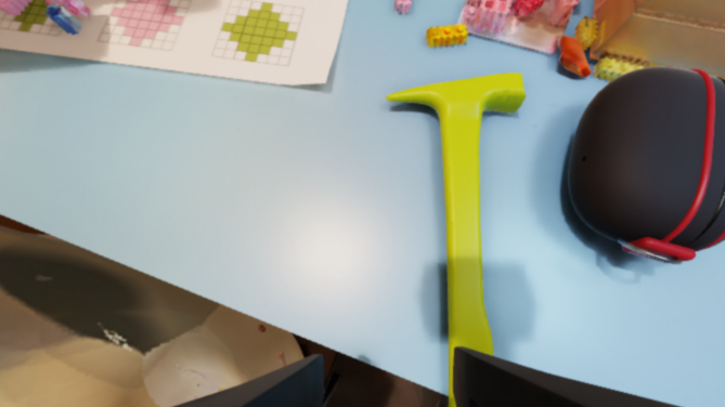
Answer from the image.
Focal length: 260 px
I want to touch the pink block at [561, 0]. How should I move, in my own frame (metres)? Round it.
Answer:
0.09 m right; 0.16 m up; 0.08 m forward
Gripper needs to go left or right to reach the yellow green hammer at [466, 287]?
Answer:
right
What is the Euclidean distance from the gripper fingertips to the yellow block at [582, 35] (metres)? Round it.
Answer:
0.20 m
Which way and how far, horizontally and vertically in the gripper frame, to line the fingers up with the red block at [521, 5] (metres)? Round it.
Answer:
0.08 m right; 0.16 m up
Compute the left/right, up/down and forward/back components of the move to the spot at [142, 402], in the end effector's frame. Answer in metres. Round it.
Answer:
0.12 m left; 0.05 m down; 0.05 m forward
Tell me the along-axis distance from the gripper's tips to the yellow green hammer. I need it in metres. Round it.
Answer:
0.04 m
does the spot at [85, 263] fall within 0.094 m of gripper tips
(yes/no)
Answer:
no
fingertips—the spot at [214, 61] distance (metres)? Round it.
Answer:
0.19 m
